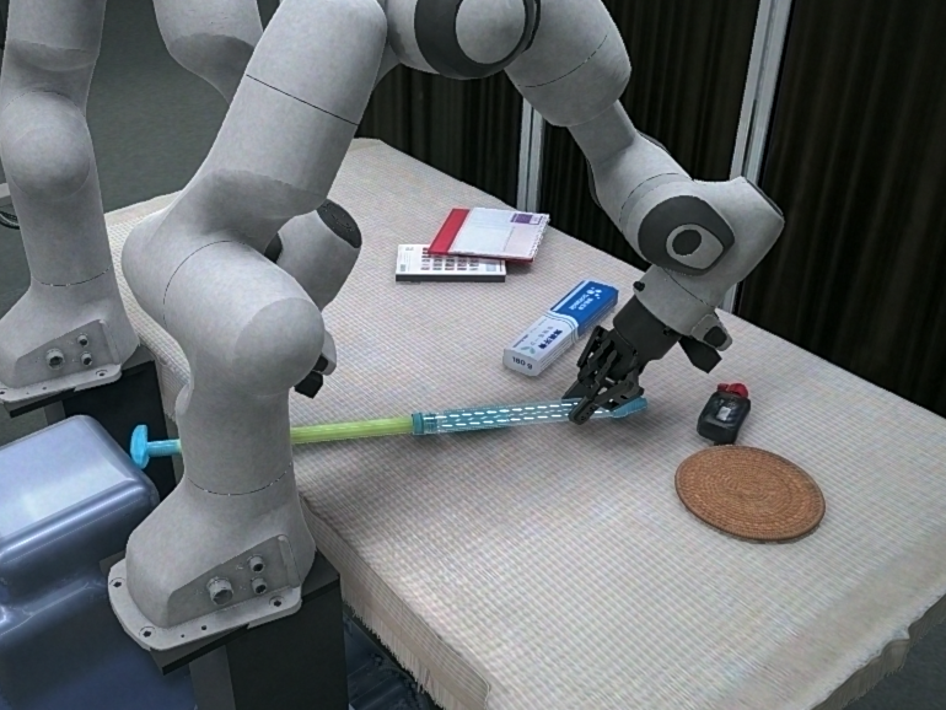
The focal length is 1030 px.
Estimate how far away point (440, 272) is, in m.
1.608
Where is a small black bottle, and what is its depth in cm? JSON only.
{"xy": [729, 417], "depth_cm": 125.2}
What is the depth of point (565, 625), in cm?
103.4
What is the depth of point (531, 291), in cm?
158.3
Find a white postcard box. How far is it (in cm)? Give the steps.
Position in the image: (428, 269)
Edge pixels: (397, 263), (504, 263)
Span in the image = 504 - 397 = 107 px
Physical span: about 17.0 cm
Depth = focal length * physical span / span in the image = 1030 * 17.0 / 107 = 163.6 cm
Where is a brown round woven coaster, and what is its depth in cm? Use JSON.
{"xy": [780, 512], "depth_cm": 114.4}
